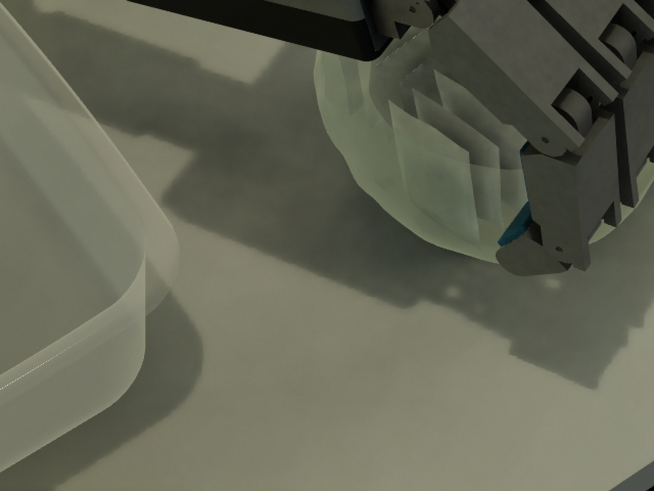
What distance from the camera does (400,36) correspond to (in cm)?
62.6

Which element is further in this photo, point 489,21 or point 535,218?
point 535,218

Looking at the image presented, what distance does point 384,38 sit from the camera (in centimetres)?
63.4

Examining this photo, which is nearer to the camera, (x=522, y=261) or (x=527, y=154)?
(x=527, y=154)

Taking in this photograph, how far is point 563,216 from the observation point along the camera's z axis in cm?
64.7

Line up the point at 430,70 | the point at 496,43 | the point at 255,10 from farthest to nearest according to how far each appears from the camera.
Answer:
the point at 430,70 > the point at 255,10 > the point at 496,43

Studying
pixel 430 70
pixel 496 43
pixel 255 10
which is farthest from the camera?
pixel 430 70

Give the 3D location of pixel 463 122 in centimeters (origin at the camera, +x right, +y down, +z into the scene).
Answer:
(5.4, -4.9, 74.8)

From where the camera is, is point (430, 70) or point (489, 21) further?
point (430, 70)

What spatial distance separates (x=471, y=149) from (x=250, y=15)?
139 millimetres

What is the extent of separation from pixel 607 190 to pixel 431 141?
11.6 cm

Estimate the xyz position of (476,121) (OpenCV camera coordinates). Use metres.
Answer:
(0.060, -0.050, 0.763)

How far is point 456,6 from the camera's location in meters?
0.60

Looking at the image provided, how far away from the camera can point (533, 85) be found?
24.02 inches

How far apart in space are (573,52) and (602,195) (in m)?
0.06

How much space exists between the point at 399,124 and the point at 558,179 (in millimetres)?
145

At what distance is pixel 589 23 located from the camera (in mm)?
626

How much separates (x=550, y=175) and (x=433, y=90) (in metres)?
0.17

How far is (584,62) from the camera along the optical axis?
0.62 m

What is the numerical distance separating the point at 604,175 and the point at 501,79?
0.06 meters

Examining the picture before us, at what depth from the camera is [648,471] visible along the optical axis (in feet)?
2.34

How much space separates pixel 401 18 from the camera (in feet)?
2.03

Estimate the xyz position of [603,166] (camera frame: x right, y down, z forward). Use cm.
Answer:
(9.4, -2.7, 64.2)
